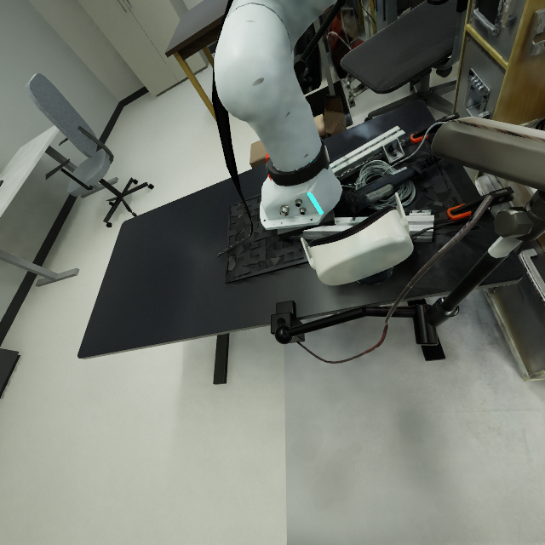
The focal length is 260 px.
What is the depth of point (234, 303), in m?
0.702
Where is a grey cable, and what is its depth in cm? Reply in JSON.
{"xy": [381, 169], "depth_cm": 67.4}
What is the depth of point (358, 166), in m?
0.704
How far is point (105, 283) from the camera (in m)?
1.004
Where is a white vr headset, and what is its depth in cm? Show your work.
Location: (377, 241)
Endpoints: (313, 268), (407, 223)
Apparent size = sqrt((407 - 313)^2 + (268 - 223)^2) = 104 px
True size ≈ 18.0 cm
Distance from the camera = focal length * true size / apparent size = 260 * 18.0 / 104 = 45.0 cm
